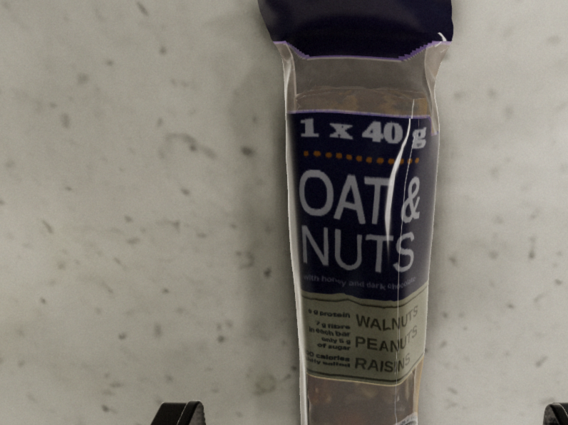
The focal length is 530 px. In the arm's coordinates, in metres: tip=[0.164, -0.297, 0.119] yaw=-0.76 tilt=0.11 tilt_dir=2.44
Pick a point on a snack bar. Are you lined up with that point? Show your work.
Snack bar: at (356, 73)
Spot straight below the gripper: (380, 346)
Error right in the picture ≈ -0.006 m
Error up in the picture ≈ 0.065 m
Picture right, in the arm's axes = (cos(yaw), sin(yaw)) = (cos(-0.76), sin(-0.76)) = (0.725, -0.689)
Picture up, in the arm's axes = (-sin(yaw), cos(yaw)) = (0.689, 0.725)
Move = error right × picture right + error up × picture up = -0.006 × (0.725, -0.689) + 0.065 × (0.689, 0.725) = (0.040, 0.051) m
Goal = tip + move = (0.164, -0.297) + (0.040, 0.051) = (0.204, -0.246) m
Distance to move = √(0.040² + 0.051²) = 0.065 m
Lined up (within 0.02 m)? 0.065 ≥ 0.02, so no
